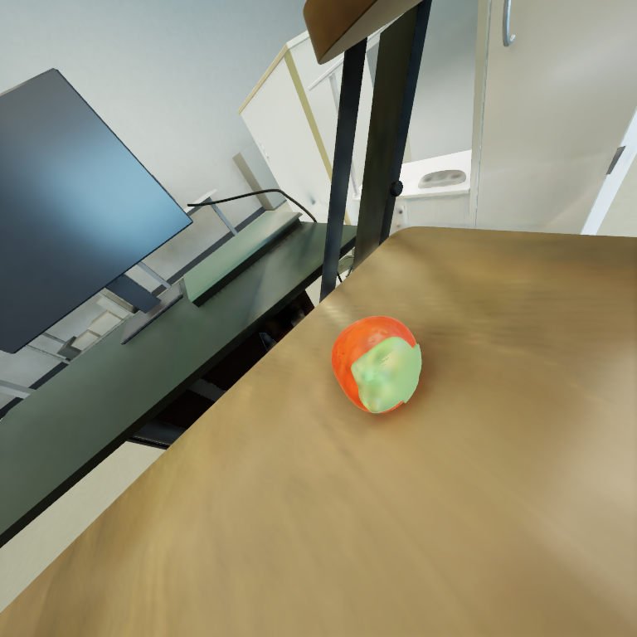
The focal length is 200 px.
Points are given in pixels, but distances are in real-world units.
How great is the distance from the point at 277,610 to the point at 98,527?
0.134m

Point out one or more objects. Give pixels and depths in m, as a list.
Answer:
- red toy strawberry (364, 364): 0.073 m
- long grey-green slab (251, 243): 0.559 m

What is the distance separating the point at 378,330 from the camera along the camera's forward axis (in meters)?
0.076

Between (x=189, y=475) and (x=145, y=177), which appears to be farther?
(x=145, y=177)

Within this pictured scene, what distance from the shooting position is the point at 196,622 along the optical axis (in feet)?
0.251

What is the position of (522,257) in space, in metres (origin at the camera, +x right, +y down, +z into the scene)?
(0.112, -0.033, 0.112)

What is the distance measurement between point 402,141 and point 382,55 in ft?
0.192

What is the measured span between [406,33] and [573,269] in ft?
0.578

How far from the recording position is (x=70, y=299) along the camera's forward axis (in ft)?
1.739

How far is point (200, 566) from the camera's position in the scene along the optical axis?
8.7 cm

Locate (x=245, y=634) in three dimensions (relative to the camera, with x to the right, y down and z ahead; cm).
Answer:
(-2.5, 10.7, 6.9)

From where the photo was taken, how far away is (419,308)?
121 mm

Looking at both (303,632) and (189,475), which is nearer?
(303,632)

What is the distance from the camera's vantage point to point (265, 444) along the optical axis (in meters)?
0.109

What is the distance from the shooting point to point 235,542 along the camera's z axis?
0.087m

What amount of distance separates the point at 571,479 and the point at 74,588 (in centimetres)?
22.6

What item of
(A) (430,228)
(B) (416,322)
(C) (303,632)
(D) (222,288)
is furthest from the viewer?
(D) (222,288)

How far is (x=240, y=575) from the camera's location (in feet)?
0.261
